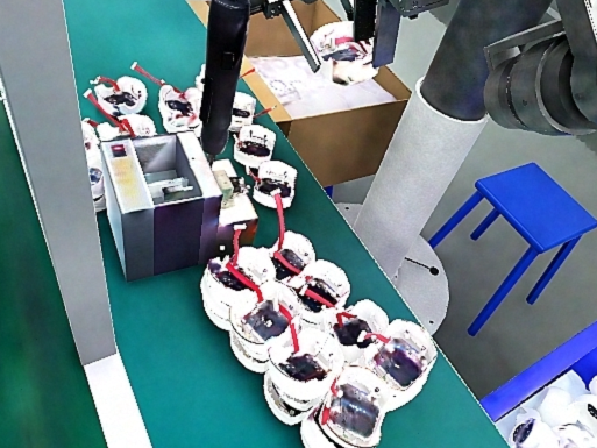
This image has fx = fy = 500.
Compute the norm of the vector from the surface at x=365, y=5 to the white housing @ x=361, y=409. Use cm. Answer in a sentence. Measured in 3D, the distance from the surface at x=365, y=5 to the white housing @ x=361, y=409 is 44.2 cm.
Looking at this photo, what's the depth of the grey metal post @ x=36, y=75 in cm? Answer in a sentence. Looking through the camera, the grey metal post @ x=36, y=75 is about 31.1 cm away.
quick q: the white housing @ x=361, y=409 under 32 cm from the cam? no
depth of the black cylinder @ x=225, y=32
Use cm. Answer in a sentence. The z-distance from the camera to the black cylinder @ x=225, y=32 is 50.6 cm.
in the picture how much farther away the surface at x=466, y=175 is than the surface at x=382, y=213
Use cm. Answer in a sentence. Compared with the surface at x=382, y=213, the surface at x=466, y=175 is farther from the lens by 109.5 cm.
Determine whether the surface at x=399, y=410 is located at a distance greater than 160 cm from the camera. no
